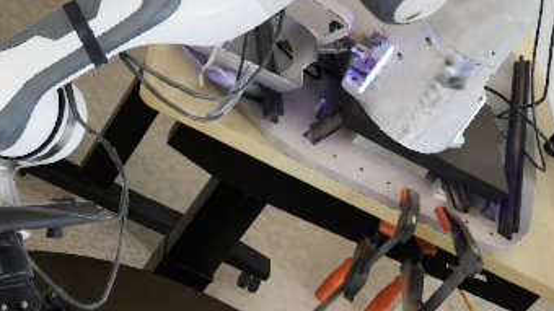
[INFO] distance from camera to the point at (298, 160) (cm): 150
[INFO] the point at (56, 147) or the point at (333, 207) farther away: point at (333, 207)
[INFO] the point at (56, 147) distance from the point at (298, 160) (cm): 39
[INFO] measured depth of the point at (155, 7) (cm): 110
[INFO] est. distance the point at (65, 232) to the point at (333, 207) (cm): 125
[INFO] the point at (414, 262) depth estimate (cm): 160
